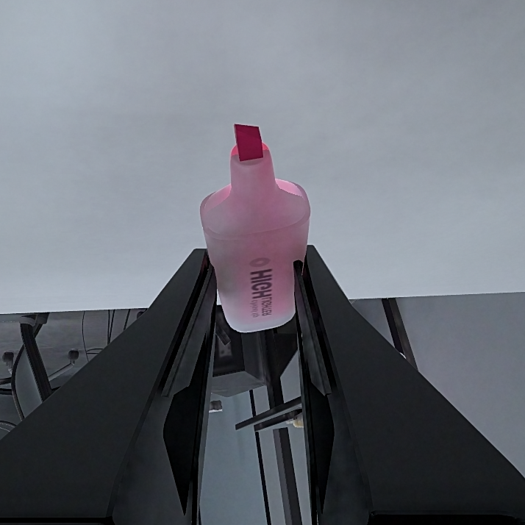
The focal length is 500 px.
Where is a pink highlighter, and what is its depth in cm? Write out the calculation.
Pixel: (271, 227)
Edges: (204, 236), (310, 213)
Span in pixels = √((310 − 204)² + (236 − 213)²) = 108 px
Actual span ≈ 2.3 cm
Distance = focal length × actual span ÷ span in pixels = 500 × 2.3 ÷ 108 = 10.6 cm
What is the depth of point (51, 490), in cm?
6.1
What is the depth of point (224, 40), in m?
0.193
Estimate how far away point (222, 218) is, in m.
0.102
